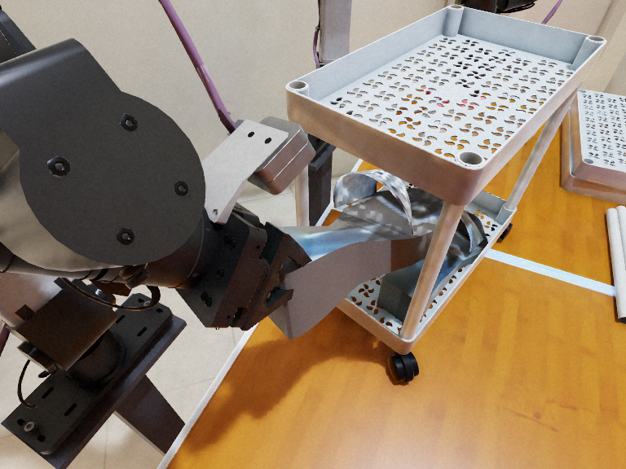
Prompt: Compute the depth difference, the point at (341, 8) minus the point at (413, 364). Answer in inches. Roughly is fine.
Response: 7

Prompt: Distance from the point at (322, 119) to the point at (77, 366) (inches)? Roughly is fine.
Response: 15

Prompt: Measure the straight-line distance from the perforated tray seen at (469, 26) to the point at (341, 8). Answer in inches. Roughly is fine.
Response: 10

Prompt: How far back from the lens is the point at (354, 111) (inches)? Roughly is fine.
Response: 15

Prompt: Less than 10 in from the camera: is that where the perforated tray seen at (469, 26) is? Reply YES or NO.
Response: NO.

Prompt: Tell me how far into the scene the point at (609, 428) sits, measured from the camera. Answer in inches. Roughly is fine.
Response: 18

Prompt: For the point at (101, 345) and the point at (322, 119), which is farther from the camera?
Response: point at (101, 345)

